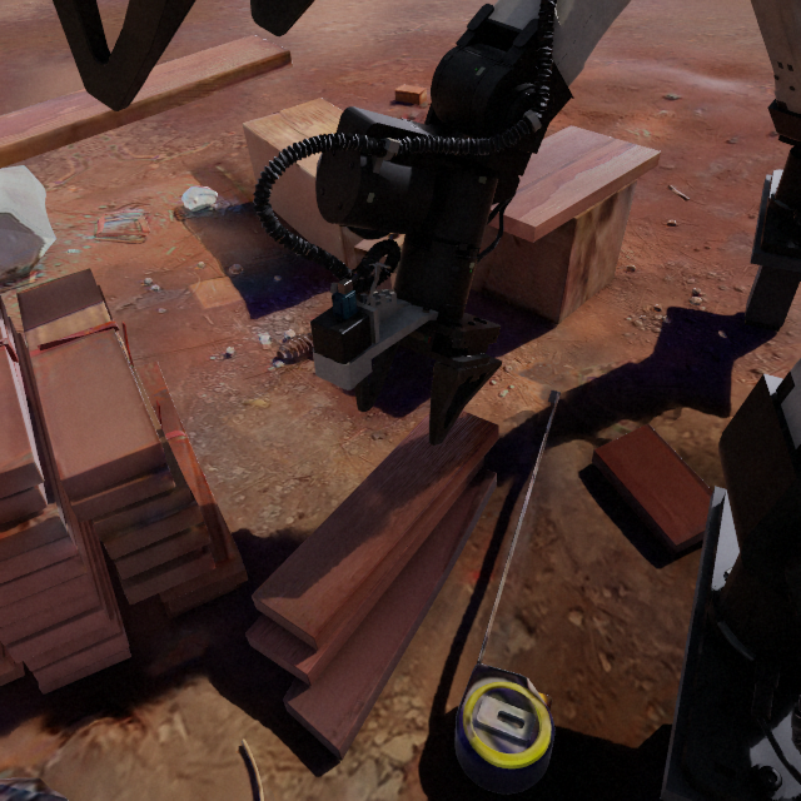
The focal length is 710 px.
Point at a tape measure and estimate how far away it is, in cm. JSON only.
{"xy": [510, 724], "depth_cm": 46.4}
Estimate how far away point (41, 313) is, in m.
0.592
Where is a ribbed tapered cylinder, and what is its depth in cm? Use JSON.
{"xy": [298, 344], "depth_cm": 83.3}
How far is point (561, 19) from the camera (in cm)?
44.5
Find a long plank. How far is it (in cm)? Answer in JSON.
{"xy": [56, 124], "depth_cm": 51.5}
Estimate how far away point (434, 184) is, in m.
0.492
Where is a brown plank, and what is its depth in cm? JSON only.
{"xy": [317, 591], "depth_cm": 53.2}
